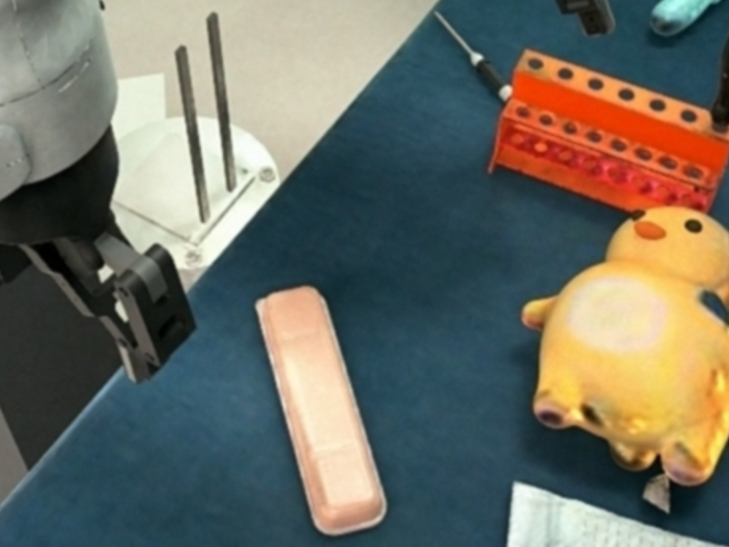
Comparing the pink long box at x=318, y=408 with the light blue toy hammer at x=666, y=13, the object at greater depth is the light blue toy hammer.
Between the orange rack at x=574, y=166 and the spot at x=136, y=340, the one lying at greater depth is the orange rack at x=574, y=166.
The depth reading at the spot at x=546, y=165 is 1100 millimeters.
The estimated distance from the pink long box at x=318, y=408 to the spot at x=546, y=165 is 299 millimeters.
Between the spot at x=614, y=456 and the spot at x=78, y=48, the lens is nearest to the spot at x=78, y=48.
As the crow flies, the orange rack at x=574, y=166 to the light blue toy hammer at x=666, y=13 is 192 millimeters.
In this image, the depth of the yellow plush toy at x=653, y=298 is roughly 927 millimeters.
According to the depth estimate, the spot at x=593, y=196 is 1084 millimeters from the camera.
